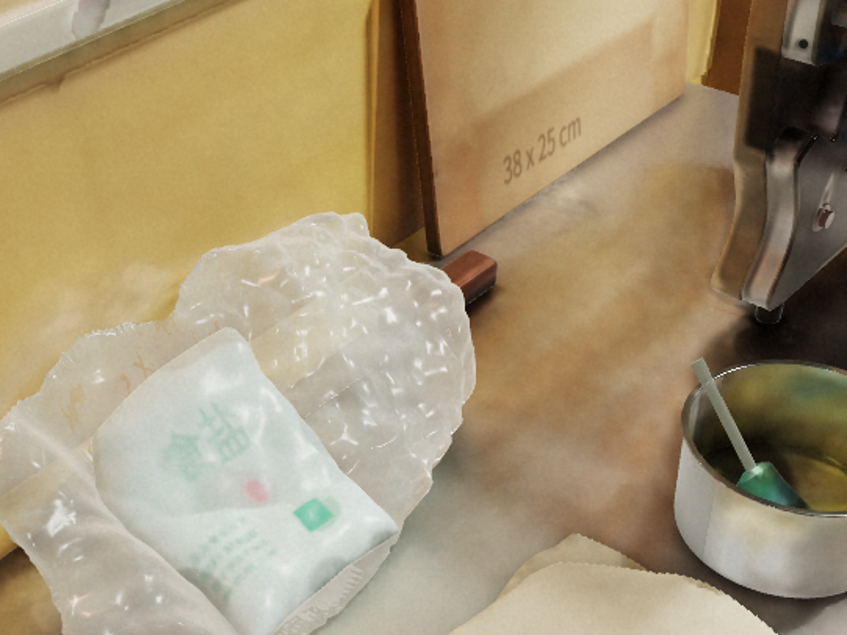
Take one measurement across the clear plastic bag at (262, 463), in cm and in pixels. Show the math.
Physical size ≈ 21.0 cm
Endpoints: (164, 320), (353, 595)
Size in the image = √((353 - 164)² + (595 - 320)²) = 334 px
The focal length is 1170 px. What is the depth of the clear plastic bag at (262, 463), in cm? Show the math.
Distance from the camera = focal length × physical size / size in the image = 1170 × 21.0 / 334 = 73.6 cm
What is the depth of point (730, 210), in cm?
97.6
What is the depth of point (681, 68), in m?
1.118
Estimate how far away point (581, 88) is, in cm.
100.5
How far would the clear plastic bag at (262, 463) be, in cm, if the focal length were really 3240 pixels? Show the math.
Distance from the camera = focal length × physical size / size in the image = 3240 × 21.0 / 334 = 203.7 cm
